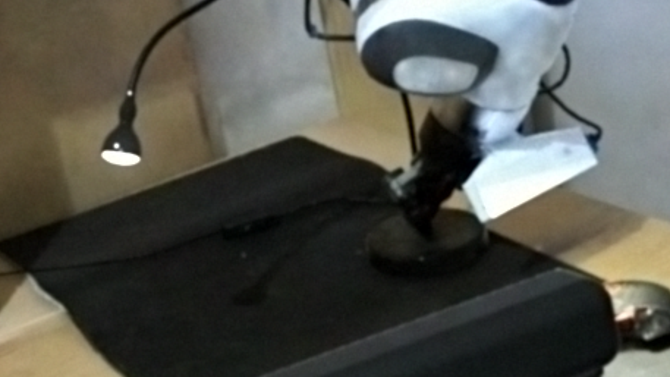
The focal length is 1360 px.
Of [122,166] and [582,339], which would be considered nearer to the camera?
[582,339]

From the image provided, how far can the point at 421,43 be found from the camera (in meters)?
1.076

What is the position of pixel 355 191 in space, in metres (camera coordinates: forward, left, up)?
(1.515, -0.023, -0.003)

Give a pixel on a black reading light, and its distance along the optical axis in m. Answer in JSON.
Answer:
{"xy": [405, 248], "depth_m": 1.337}

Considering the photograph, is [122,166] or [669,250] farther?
[122,166]

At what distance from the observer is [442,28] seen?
1.078 meters

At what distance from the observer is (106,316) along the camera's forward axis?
1355mm

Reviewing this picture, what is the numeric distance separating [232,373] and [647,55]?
0.828 meters

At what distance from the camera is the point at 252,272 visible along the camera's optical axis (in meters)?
1.400

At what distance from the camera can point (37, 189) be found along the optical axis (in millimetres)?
1579

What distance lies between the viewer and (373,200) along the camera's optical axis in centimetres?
149.6

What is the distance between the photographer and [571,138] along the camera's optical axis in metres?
1.230

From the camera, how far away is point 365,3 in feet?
3.631

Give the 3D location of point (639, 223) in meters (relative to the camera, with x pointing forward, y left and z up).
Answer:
(1.361, -0.307, -0.035)

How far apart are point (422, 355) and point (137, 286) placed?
3.296 feet

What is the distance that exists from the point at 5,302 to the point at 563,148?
1.936 feet

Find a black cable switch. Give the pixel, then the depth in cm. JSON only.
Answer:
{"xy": [232, 228], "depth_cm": 143.8}

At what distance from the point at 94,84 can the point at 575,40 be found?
0.689m

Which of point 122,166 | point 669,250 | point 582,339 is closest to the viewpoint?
point 582,339
